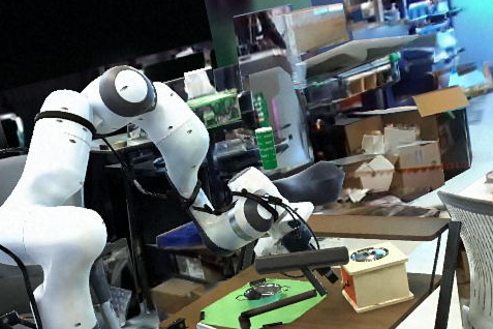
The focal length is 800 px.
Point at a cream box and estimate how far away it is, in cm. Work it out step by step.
Pixel: (380, 281)
Edge pixels: (341, 285), (406, 269)
Size in pixels = √((406 − 341)² + (285 − 269)²) = 67 px
Real size ≈ 16.8 cm
Distance = focal length × real size / size in pixels = 800 × 16.8 / 67 = 200.6 cm
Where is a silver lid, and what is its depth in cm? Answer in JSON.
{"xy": [375, 251], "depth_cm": 204.2}
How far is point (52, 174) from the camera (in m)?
1.52
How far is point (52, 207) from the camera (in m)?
1.51
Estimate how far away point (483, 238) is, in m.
2.11
